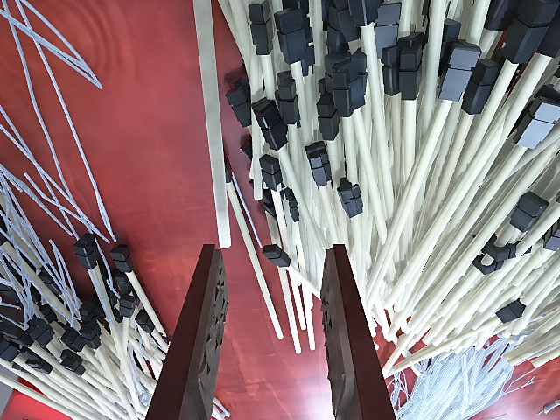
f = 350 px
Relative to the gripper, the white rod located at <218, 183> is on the left.
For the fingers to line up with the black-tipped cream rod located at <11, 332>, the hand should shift nineteen centimetres to the left.
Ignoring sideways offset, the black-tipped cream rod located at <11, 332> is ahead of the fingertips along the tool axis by six centimetres.
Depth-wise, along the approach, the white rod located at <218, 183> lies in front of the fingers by three centimetres.
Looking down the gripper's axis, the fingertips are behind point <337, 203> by nine centimetres.
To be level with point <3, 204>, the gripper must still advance eleven centimetres.
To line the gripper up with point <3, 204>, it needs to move nineteen centimetres to the left.
